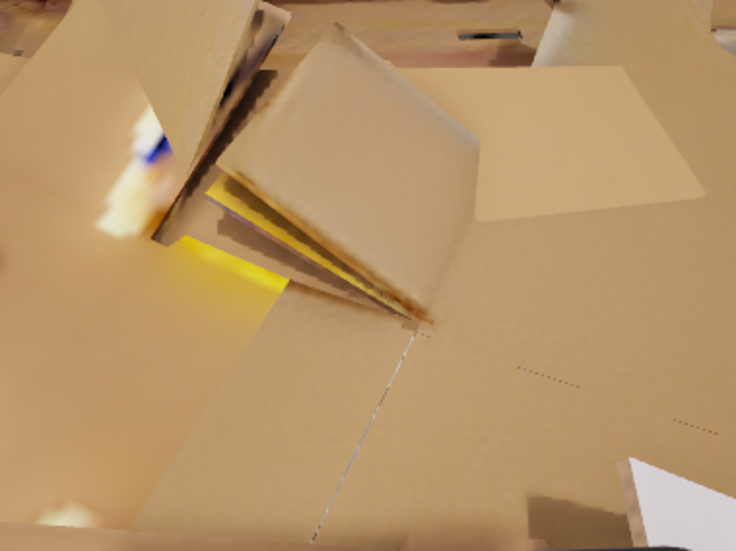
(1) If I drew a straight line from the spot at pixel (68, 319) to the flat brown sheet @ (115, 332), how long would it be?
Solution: 0.6 inches
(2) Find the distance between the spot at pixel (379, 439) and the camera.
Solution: 7.5 inches
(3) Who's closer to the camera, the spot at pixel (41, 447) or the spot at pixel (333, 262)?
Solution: the spot at pixel (41, 447)
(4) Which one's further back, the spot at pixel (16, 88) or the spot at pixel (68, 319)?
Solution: the spot at pixel (16, 88)
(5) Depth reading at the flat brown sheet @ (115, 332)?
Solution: 8.2 inches
